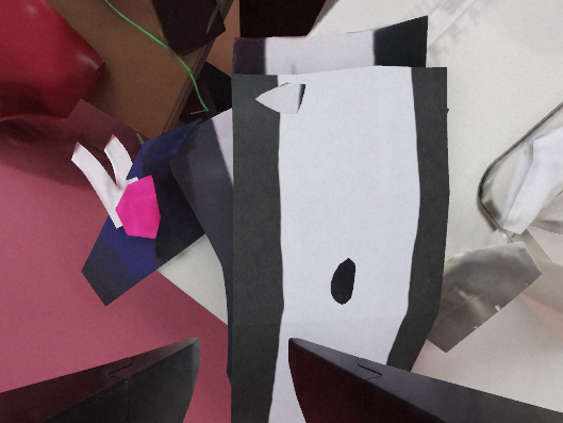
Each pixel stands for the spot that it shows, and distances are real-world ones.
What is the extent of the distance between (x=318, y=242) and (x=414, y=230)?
1.63 inches

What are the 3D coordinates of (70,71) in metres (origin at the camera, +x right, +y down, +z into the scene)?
(-0.267, -0.174, 0.264)

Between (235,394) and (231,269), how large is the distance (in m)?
0.06

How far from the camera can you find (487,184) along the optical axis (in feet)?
0.47

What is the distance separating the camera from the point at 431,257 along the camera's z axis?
116 mm

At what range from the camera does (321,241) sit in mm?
105

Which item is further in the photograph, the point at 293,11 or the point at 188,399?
the point at 293,11

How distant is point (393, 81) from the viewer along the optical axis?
110 millimetres

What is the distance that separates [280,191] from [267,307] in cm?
5.0

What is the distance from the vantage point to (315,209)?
10.3cm

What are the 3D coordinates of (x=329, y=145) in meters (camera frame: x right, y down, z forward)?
(0.017, -0.027, 0.105)

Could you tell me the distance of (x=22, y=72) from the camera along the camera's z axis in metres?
0.22

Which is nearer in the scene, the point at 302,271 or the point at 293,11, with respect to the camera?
the point at 302,271

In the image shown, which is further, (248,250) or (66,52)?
(66,52)

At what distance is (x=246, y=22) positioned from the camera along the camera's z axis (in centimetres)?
50.3

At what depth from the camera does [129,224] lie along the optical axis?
105 mm

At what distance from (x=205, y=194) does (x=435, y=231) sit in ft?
0.33
